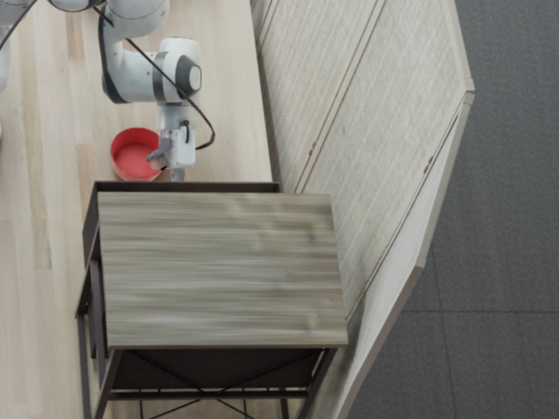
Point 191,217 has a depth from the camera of 430 centimetres.
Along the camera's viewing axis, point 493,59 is 617 centimetres out.
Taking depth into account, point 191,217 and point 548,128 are 199 centimetres apart.
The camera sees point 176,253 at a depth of 426 centimetres.
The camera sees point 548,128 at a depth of 609 centimetres.
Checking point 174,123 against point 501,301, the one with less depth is point 174,123.
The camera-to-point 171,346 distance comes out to 417 centimetres.
